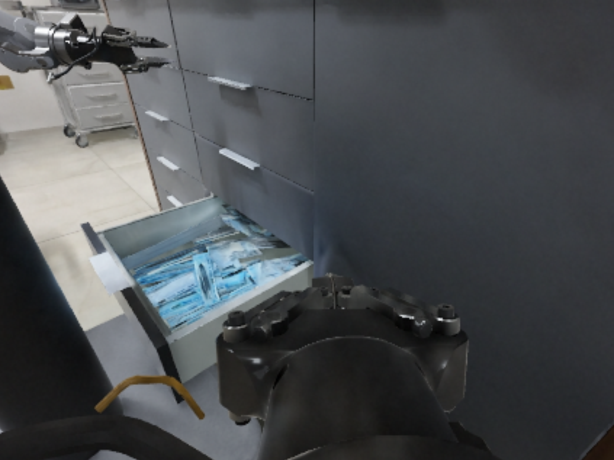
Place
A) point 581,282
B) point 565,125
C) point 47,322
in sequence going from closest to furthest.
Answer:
point 565,125, point 581,282, point 47,322

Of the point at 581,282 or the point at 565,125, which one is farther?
the point at 581,282

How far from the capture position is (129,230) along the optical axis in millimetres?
880

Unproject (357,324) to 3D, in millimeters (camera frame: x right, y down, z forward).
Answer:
(20, 37, 128)

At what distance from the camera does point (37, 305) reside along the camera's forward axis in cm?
40.9

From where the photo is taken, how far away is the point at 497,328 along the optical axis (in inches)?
15.85

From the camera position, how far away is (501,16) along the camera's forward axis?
0.945 feet

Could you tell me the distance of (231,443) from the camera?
0.55m

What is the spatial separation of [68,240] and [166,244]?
0.95m

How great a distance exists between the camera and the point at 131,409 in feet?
1.96

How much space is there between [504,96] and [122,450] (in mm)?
377

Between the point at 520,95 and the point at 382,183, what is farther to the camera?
the point at 382,183

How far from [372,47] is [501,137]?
194mm

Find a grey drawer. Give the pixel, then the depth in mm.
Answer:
(174,140), 1050 mm

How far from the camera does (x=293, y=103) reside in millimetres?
555

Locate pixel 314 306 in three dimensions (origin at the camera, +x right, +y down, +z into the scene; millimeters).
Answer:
(4, 35, 149)

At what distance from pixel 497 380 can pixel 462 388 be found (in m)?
0.41

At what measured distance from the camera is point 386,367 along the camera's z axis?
78 mm
